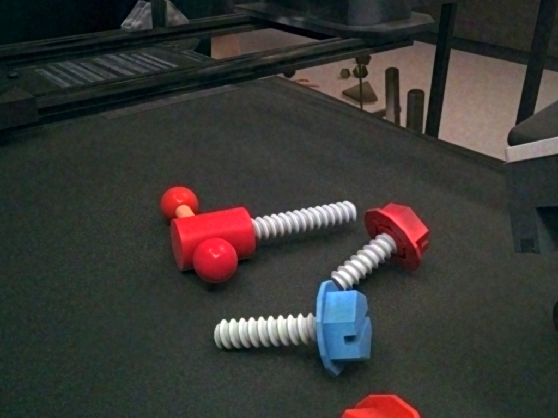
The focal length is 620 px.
Depth to the red headed screw seen at (388,237), please. In metres, please. A rough figure will do. Digits only. 0.29
Is the blue headed toy screw seen at (340,345) less than 0.1 m from the camera? No
Camera-to-surface at (104,321) range in metres? A rough figure will do. Digits only. 0.26
